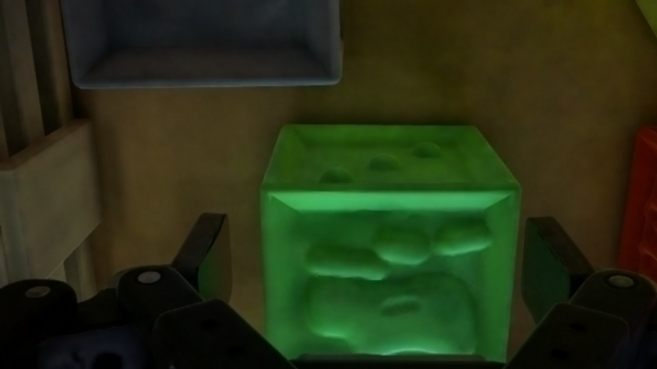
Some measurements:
1. Does the point at x=81, y=95 appear on the left or right relative to the tool tip?
To line up with the point at x=81, y=95, the gripper must shift left.
2. Operator check: the point at x=526, y=126 left or right of TCP?
Compared with the jaws, the point at x=526, y=126 is off to the right.
3. How far off is the point at x=651, y=226 from the fingertips in each gripper direction? No need to be exact.
From the current fingertip position, the point at x=651, y=226 is reached by moving 8 centimeters right, 0 centimeters up and 1 centimeter forward.
4. Determine, in the wrist camera frame, whether the TCP must shift up or down to point straight at the point at x=81, y=95.
To be aimed dead at the point at x=81, y=95, I should move in my camera view up.
